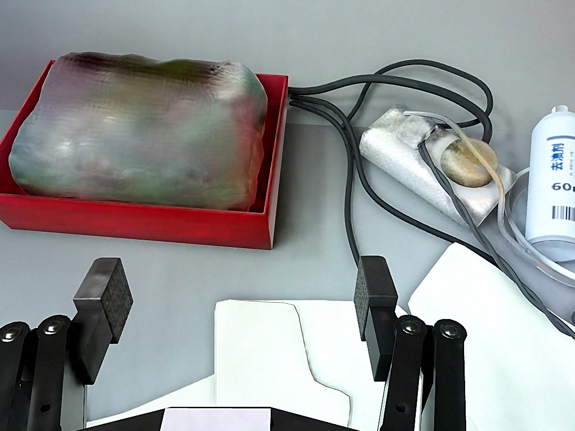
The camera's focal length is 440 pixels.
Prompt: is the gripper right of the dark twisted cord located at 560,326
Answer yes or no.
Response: no

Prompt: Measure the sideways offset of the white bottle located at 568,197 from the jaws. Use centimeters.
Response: About 22.0 cm right, I think.

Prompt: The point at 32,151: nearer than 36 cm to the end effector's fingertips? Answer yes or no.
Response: yes

